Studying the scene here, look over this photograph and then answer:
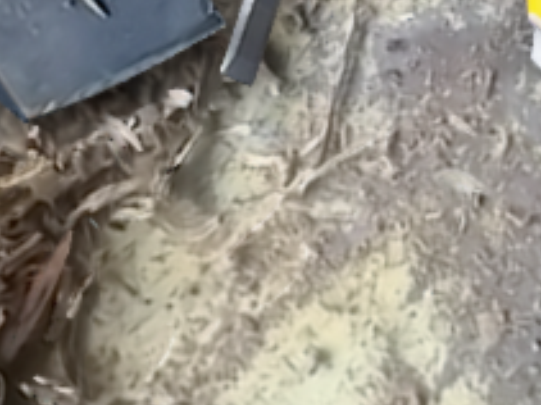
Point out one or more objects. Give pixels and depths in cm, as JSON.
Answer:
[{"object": "dark blue-grey rectangular block", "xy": [39, 11], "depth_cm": 57.3}]

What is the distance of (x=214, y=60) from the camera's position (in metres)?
0.589

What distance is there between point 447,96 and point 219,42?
0.250 ft

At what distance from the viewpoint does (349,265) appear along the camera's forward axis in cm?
57.0

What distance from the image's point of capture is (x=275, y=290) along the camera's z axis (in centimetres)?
56.5

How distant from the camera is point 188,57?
1.926 ft

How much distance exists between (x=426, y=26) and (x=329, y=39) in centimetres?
3.4

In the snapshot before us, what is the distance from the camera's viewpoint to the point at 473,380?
559mm

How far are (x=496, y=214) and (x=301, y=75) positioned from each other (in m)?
0.078

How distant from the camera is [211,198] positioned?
1.889 ft

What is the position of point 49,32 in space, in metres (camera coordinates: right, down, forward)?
(-0.068, -0.053, 0.572)

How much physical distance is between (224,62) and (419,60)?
69mm

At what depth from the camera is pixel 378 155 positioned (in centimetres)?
58.4

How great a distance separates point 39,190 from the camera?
0.562 m

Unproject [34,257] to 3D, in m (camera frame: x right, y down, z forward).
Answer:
(-0.070, 0.016, 0.555)
